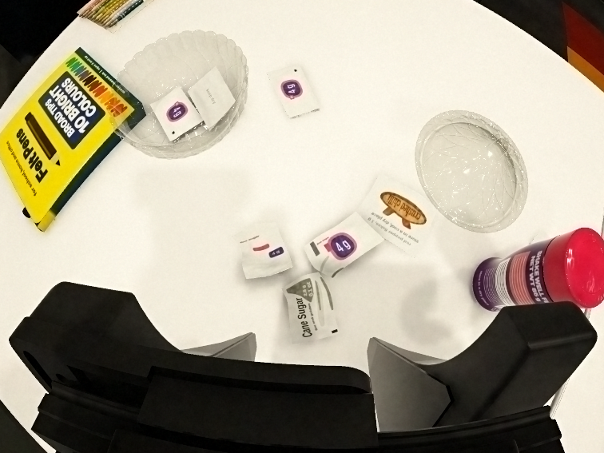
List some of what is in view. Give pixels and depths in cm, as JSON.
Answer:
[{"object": "purple bottle", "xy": [495, 293], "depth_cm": 22.0}, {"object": "clear bowl", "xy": [183, 57], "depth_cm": 27.5}, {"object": "white sugar packet", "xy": [317, 324], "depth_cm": 24.4}, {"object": "condiment packet", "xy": [401, 223], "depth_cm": 26.6}, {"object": "clear round container", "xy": [461, 179], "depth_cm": 25.2}]

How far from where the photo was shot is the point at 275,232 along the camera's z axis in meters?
0.27

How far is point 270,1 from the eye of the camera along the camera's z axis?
0.33 m

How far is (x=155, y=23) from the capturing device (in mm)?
326

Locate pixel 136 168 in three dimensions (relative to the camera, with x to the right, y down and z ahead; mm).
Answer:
(-156, -53, 279)

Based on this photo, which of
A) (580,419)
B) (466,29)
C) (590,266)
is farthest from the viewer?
(466,29)

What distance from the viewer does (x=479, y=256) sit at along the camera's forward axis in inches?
10.33

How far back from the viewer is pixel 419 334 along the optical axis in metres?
0.25

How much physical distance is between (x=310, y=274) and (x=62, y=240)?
0.24 metres

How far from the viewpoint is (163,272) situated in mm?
258

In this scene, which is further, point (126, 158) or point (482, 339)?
point (126, 158)

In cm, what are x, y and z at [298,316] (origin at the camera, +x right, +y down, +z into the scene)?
(-0.3, 6.9, 24.5)

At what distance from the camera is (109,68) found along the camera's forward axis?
31.0 centimetres

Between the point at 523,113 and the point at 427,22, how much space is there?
0.16 metres

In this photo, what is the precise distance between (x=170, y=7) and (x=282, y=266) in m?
0.36

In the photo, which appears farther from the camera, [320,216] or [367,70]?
[367,70]

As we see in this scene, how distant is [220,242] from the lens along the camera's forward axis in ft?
0.87

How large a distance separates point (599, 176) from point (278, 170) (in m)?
0.39
